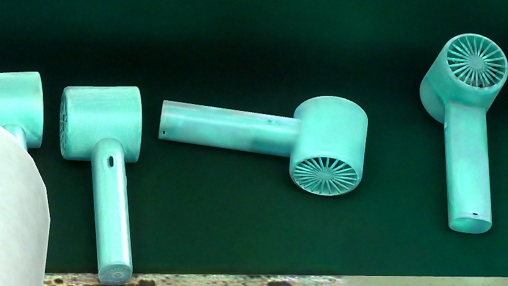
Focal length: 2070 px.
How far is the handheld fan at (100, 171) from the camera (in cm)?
152.1
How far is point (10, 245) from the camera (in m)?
0.707
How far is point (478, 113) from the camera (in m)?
1.541
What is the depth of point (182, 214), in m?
1.480
